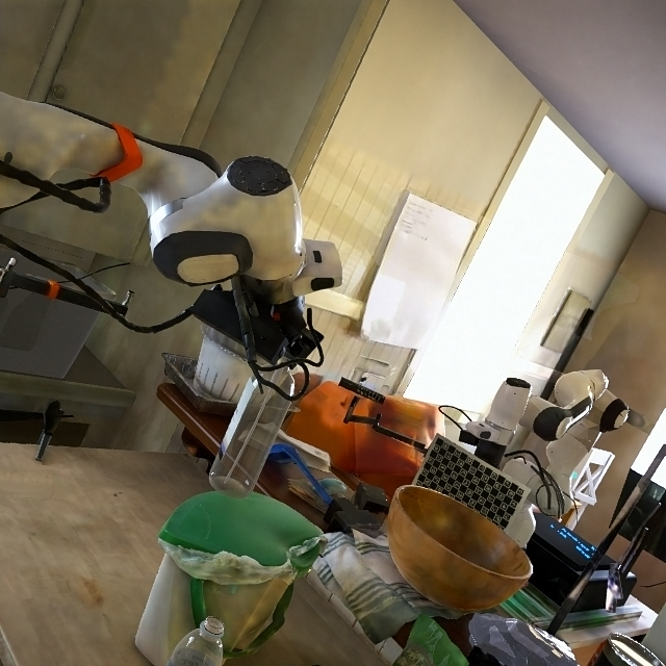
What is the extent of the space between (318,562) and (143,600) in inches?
12.32

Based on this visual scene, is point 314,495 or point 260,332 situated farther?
point 314,495

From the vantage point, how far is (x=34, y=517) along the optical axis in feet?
4.047

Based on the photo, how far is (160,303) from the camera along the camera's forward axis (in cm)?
201.7

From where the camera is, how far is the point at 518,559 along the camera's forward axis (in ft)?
4.288

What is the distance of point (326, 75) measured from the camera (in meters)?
1.739

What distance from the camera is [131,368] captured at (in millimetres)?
2051

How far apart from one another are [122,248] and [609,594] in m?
1.873

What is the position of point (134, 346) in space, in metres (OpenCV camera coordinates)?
(-0.588, 0.039, 2.062)

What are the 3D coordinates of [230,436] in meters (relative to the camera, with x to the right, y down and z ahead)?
(-0.151, 0.152, 1.022)

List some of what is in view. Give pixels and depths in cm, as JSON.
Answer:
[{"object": "wooden bowl", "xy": [494, 564], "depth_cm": 134.3}, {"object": "pan", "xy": [177, 364], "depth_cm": 176.2}, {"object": "soap dispenser bottle", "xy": [237, 471], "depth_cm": 101.3}, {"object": "translucent liner", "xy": [233, 570], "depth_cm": 95.1}]

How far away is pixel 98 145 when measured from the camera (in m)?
0.763

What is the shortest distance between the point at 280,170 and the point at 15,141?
10.63 inches

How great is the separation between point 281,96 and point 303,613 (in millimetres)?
1270

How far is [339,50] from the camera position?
172.3 centimetres

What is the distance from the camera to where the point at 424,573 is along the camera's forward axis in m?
1.177

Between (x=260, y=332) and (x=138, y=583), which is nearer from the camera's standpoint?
(x=260, y=332)

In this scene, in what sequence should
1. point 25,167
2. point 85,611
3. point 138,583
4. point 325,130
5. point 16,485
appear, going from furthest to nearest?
point 325,130, point 16,485, point 138,583, point 85,611, point 25,167
